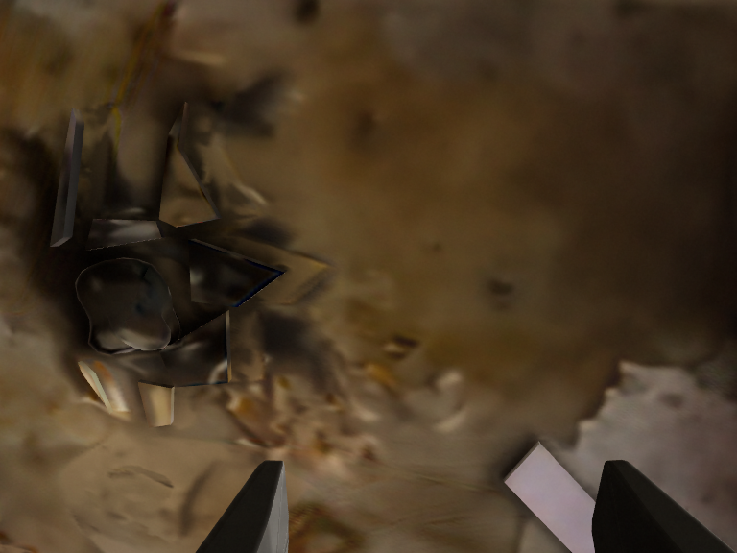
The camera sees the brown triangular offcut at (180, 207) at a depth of 0.256 m.
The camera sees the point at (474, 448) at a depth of 0.271 m.
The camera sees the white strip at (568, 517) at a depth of 0.269 m.
